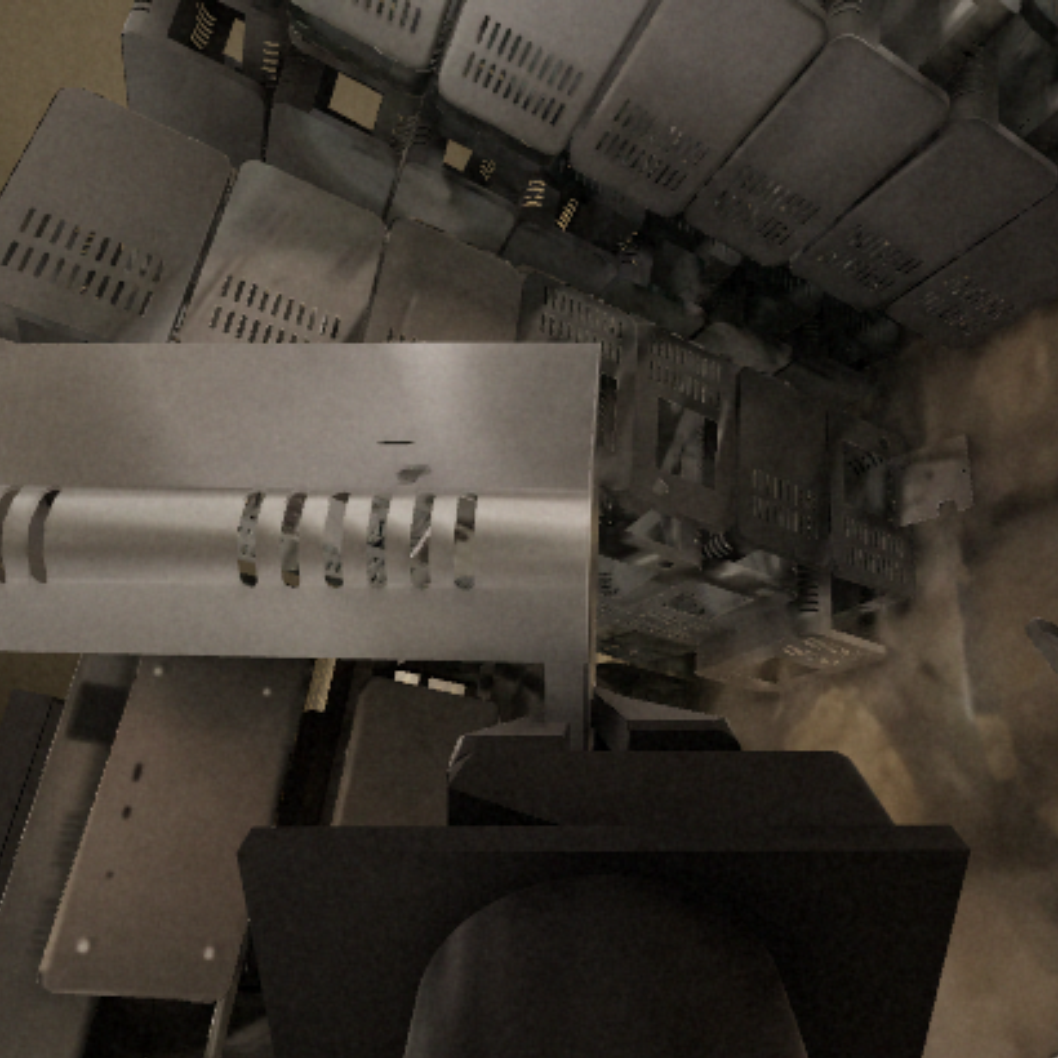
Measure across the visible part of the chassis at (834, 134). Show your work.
Actual size ≈ 18.8 cm
Edge pixels: (751, 257), (891, 51)
Apparent size = √((891 - 751)² + (257 - 51)²) = 249 px
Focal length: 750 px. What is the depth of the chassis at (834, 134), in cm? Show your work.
Depth = focal length · actual size / apparent size = 750 · 18.8 / 249 = 56.6 cm
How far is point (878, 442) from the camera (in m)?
0.815
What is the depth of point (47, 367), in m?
0.252
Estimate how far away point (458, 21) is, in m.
0.520
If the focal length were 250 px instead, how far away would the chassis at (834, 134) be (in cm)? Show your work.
Depth = focal length · actual size / apparent size = 250 · 18.8 / 249 = 18.9 cm
